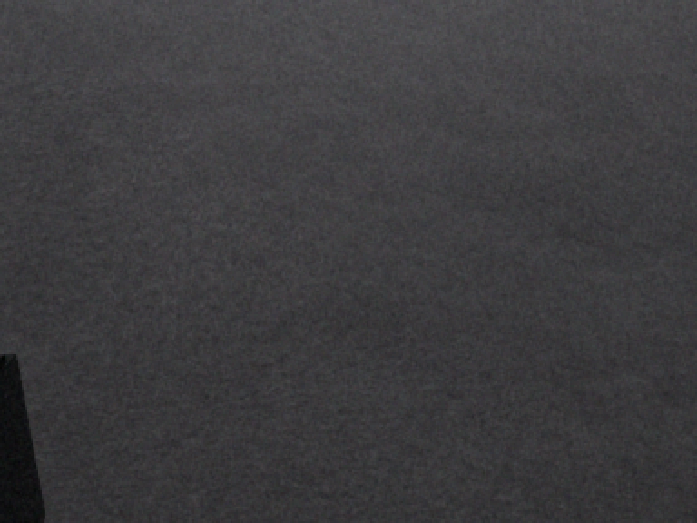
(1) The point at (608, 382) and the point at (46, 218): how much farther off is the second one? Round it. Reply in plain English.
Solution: Relative to the camera, the point at (46, 218) is deeper than the point at (608, 382) by 6 centimeters.
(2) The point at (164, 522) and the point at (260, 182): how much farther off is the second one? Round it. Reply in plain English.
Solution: Relative to the camera, the point at (260, 182) is deeper than the point at (164, 522) by 12 centimeters.
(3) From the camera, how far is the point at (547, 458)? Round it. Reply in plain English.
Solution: Relative to the camera, the point at (547, 458) sits at a depth of 24 centimeters.
